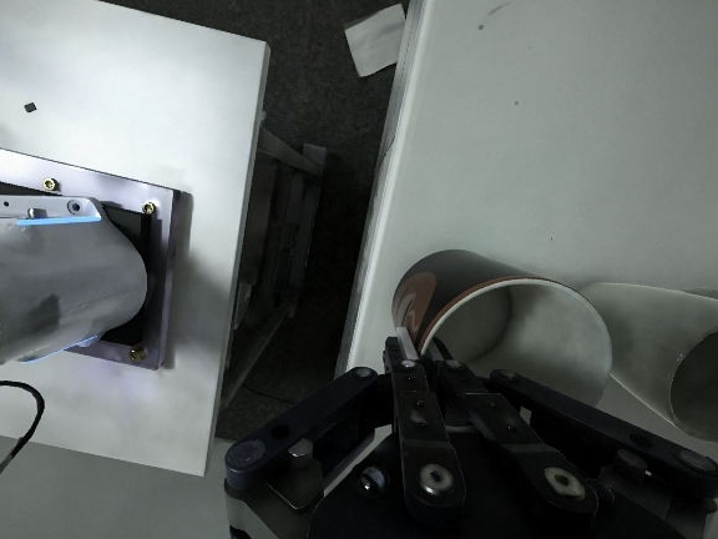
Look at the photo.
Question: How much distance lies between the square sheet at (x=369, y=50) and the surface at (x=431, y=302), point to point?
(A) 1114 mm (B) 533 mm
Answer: (A) 1114 mm

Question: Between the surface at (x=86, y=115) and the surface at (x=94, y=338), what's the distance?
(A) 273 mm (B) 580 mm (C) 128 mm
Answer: (A) 273 mm

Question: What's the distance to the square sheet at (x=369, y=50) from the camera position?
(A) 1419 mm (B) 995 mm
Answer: (B) 995 mm

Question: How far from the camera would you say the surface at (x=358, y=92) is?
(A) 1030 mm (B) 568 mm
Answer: (A) 1030 mm

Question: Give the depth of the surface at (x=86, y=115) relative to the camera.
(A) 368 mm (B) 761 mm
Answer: (A) 368 mm

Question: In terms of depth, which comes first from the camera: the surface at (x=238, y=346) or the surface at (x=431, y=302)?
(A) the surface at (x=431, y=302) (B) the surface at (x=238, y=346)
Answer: (A) the surface at (x=431, y=302)

